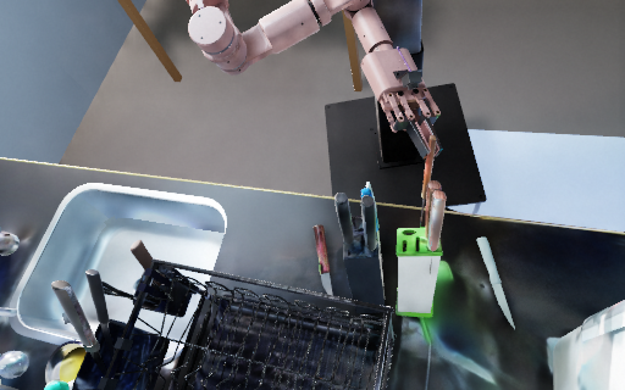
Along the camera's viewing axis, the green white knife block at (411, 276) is 0.749 m out.
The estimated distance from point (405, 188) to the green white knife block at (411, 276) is 0.912 m.
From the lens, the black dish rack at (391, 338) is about 0.756 m away.
